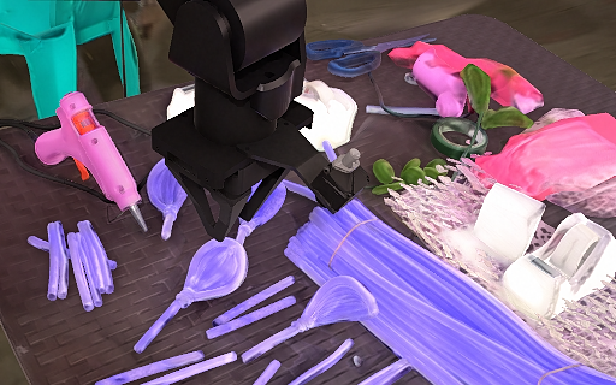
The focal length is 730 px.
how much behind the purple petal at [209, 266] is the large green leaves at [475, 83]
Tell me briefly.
By about 16.0 cm.

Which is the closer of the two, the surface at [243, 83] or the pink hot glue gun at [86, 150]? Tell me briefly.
It looks like the surface at [243, 83] is nearer.

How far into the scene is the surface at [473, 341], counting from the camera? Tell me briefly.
Somewhere near 52.8 cm.

